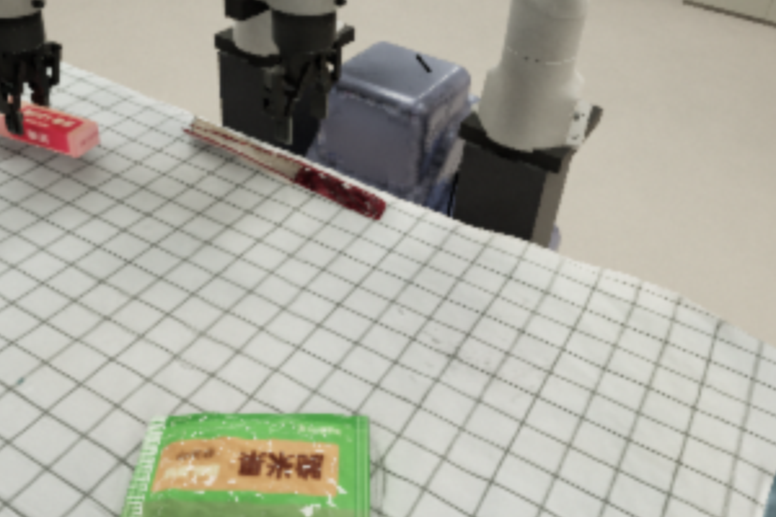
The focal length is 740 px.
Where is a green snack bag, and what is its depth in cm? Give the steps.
Position in the image: (311, 464)
Edges: (134, 471), (369, 476)
Size in pixels = √((369 − 134)² + (476 − 471)²) = 235 px
Physical size ≈ 19.6 cm
Depth = focal length × physical size ÷ size in pixels = 740 × 19.6 ÷ 235 = 61.7 cm
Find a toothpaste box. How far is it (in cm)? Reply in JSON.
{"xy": [58, 138], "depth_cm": 96.9}
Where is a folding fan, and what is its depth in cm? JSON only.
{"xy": [303, 177], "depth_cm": 100.2}
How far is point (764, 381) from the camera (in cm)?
79.6
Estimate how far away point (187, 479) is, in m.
0.604
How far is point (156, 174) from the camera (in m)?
0.998
